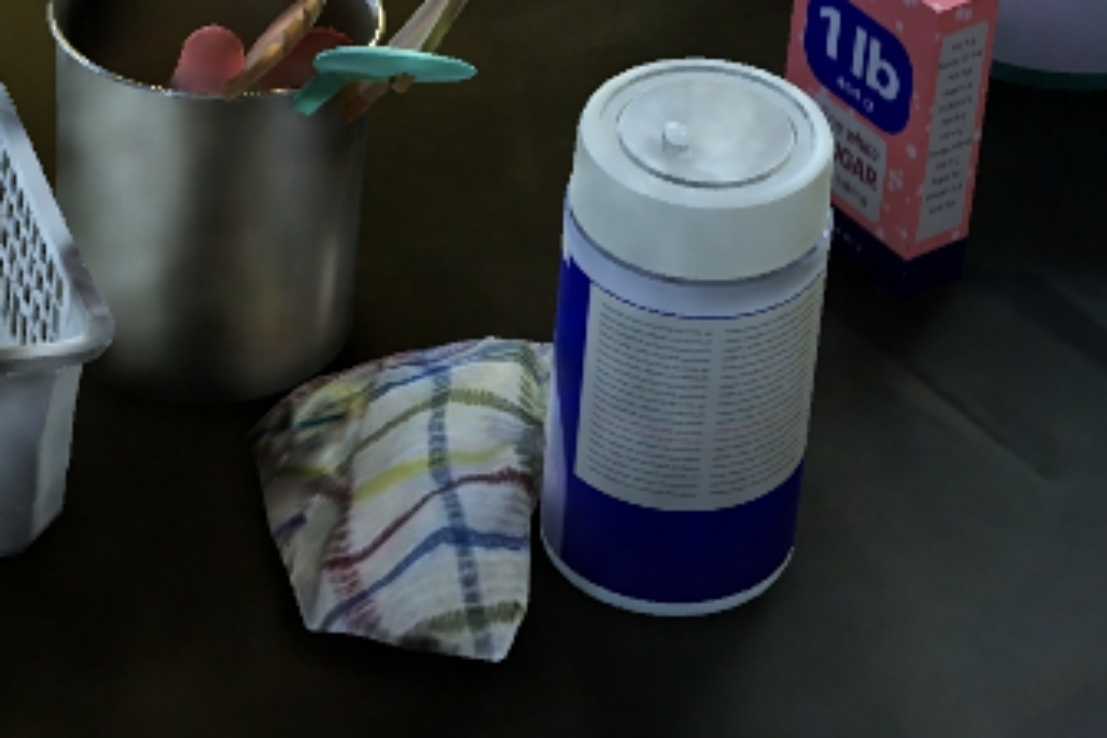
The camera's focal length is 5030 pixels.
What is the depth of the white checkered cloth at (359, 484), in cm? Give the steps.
Actual size ≈ 12.2 cm
Endpoints: (260, 473), (536, 504)
Apparent size = √((536 - 260)² + (504 - 473)²) = 278 px
Distance = focal length × actual size / apparent size = 5030 × 12.2 / 278 = 220.7 cm
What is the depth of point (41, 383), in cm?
204.7
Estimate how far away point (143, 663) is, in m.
2.04
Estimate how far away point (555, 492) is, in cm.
209.3
